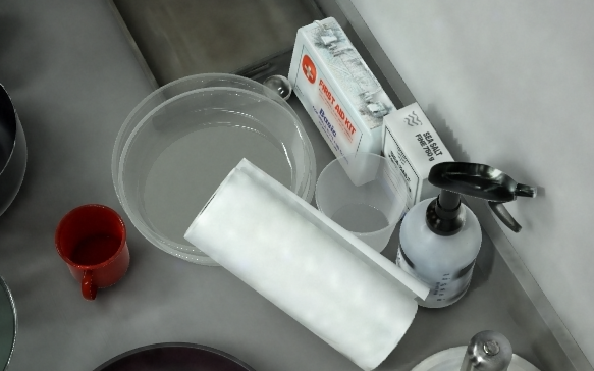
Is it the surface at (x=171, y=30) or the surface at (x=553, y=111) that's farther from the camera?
The surface at (x=171, y=30), I'd say.
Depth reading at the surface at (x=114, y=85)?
About 1.79 metres from the camera.
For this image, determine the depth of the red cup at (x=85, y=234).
It's about 1.66 metres away.
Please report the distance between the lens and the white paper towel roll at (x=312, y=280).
Close to 1.49 metres.
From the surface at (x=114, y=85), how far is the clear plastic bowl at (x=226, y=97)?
About 0.18 metres, straight-line.
